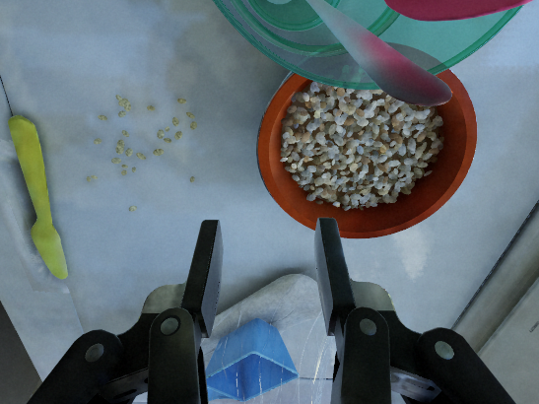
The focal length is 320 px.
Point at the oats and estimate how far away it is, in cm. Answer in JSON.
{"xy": [353, 131], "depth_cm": 17.7}
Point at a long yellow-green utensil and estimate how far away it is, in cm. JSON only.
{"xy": [49, 247], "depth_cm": 29.1}
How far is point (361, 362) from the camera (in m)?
0.080
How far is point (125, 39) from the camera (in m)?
0.201
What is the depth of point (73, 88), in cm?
21.7
